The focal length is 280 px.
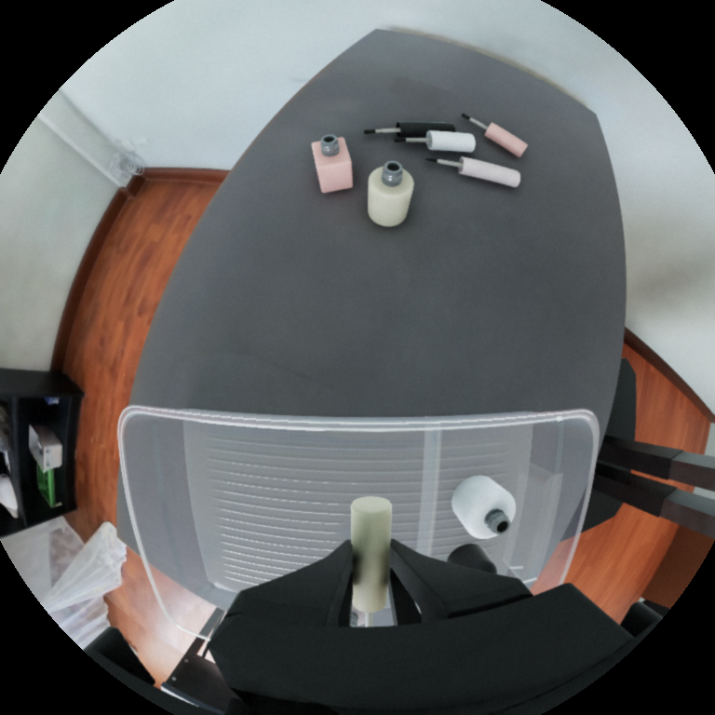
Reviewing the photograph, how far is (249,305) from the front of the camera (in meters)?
0.18

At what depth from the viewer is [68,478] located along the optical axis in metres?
0.83

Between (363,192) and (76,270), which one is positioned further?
(76,270)

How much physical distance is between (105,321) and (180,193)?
0.73 m

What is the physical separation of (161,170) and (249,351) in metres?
1.52

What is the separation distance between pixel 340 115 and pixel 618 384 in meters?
1.06

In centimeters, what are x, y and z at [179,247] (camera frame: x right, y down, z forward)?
(-78.1, -48.3, 97.1)

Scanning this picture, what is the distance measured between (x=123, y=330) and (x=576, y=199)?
1507 millimetres

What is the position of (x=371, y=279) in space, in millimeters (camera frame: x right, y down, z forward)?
(10, -53, 183)

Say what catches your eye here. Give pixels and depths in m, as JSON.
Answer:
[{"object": "cream bottle", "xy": [384, 202], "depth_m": 0.156}, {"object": "pale pink brush cap", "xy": [490, 170], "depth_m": 0.175}, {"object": "cream brush cap", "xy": [375, 536], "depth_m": 0.087}, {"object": "white bottle", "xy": [489, 508], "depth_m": 0.133}, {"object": "pink square bottle", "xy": [333, 166], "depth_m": 0.160}]

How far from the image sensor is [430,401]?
175 mm

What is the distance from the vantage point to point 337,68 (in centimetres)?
20.8

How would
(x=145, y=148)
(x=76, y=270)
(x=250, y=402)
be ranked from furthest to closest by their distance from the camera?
(x=76, y=270) > (x=145, y=148) > (x=250, y=402)

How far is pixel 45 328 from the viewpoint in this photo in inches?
30.12

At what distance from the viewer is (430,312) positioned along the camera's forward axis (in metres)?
0.18

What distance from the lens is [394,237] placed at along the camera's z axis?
0.607 ft

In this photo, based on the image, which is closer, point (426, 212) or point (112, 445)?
point (426, 212)

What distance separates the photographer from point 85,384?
36.78 inches
